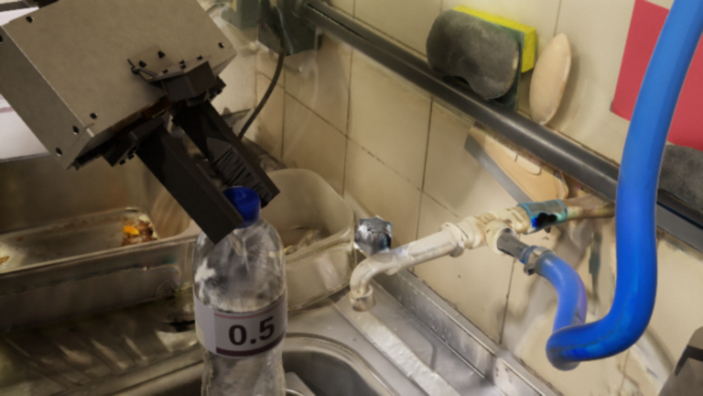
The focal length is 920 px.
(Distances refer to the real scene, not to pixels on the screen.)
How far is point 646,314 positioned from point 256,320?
10.25 inches

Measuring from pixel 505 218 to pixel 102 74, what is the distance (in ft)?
1.178

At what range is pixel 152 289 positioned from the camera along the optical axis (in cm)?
107.9

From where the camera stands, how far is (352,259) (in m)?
1.101

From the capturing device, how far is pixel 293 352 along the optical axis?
1.066 meters

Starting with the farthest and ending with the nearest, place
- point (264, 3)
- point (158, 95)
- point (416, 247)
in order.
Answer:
point (264, 3)
point (416, 247)
point (158, 95)

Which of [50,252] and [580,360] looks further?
[50,252]

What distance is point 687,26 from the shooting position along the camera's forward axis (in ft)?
1.583

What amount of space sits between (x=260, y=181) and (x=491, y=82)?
0.312 m

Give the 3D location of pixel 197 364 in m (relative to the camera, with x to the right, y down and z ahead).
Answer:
(-0.170, 0.183, 1.008)

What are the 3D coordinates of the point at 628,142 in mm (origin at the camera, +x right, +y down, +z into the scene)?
(146, -29, 483)

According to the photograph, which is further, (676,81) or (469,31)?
(469,31)

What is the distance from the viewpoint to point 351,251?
43.01 inches

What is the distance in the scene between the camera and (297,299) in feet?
3.533

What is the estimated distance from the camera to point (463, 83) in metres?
0.892

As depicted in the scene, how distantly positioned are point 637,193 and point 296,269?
621 mm

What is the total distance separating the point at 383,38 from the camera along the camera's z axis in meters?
0.988
